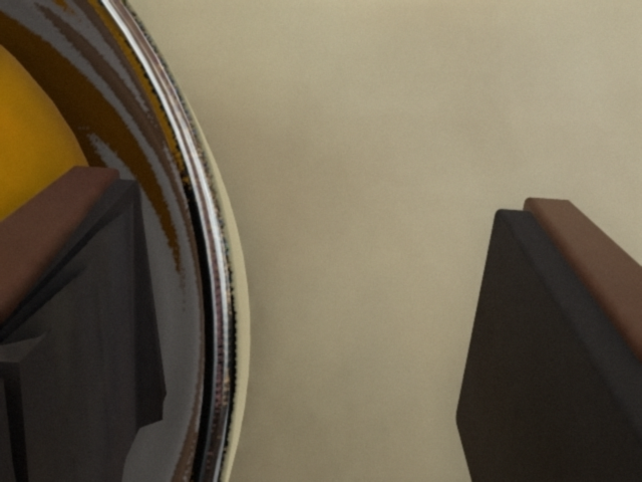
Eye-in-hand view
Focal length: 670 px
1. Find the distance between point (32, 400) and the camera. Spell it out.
Thirty-eight millimetres
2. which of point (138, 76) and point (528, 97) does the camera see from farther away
Point (528, 97)
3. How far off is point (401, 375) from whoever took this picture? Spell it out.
One hundred twenty-four millimetres
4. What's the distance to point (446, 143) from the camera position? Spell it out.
One hundred twenty-eight millimetres
